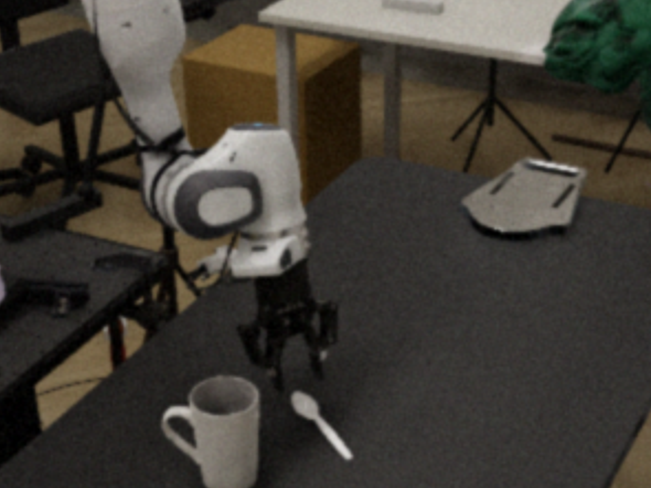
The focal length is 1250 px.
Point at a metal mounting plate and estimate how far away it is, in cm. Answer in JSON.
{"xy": [532, 197], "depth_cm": 214.8}
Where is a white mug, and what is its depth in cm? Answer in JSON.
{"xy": [230, 409], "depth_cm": 157.4}
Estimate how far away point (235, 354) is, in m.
1.824
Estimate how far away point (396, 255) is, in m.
2.045
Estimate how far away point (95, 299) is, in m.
1.917
